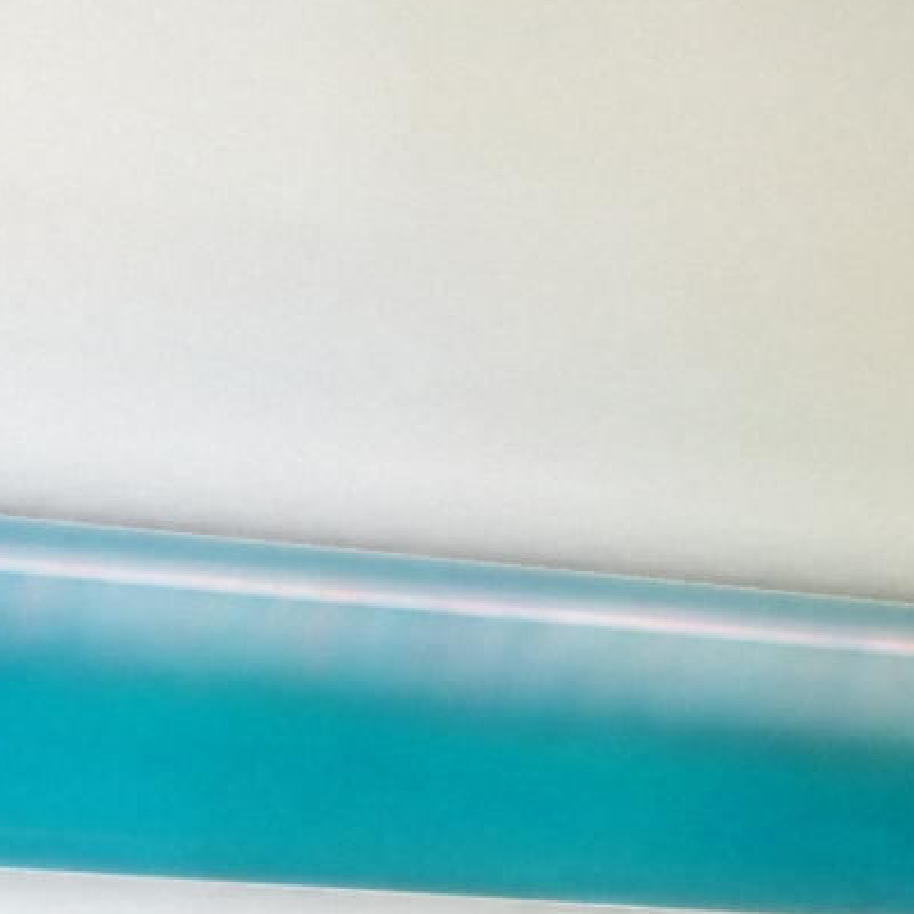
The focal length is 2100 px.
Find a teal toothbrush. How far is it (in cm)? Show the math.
Location: (129, 727)
Edges: (718, 913), (749, 587)
Span in the image = √((749 − 718)² + (913 − 587)²) = 327 px
Physical span ≈ 1.4 cm
Depth = focal length × physical span ÷ span in the image = 2100 × 1.4 ÷ 327 = 9.0 cm
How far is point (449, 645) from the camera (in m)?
0.085
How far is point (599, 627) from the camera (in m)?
0.087
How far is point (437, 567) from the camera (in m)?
0.088
